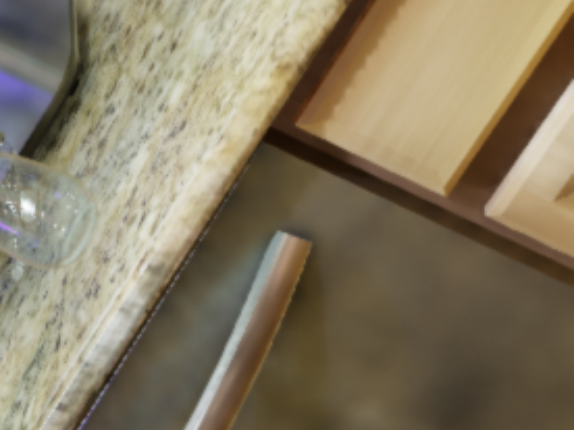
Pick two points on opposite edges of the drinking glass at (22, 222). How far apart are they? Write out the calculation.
Actual size ≈ 8.1 cm
Edges: (7, 253), (51, 166)
Size in pixels = sqrt((51 - 7)^2 + (253 - 166)^2) = 97 px
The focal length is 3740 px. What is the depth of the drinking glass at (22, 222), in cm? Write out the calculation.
Depth = focal length * actual size / size in pixels = 3740 * 8.1 / 97 = 312.3 cm
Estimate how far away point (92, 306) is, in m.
3.03
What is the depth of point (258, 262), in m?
2.99
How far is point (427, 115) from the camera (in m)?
2.90
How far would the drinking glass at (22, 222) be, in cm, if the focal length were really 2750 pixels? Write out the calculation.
Depth = focal length * actual size / size in pixels = 2750 * 8.1 / 97 = 229.6 cm
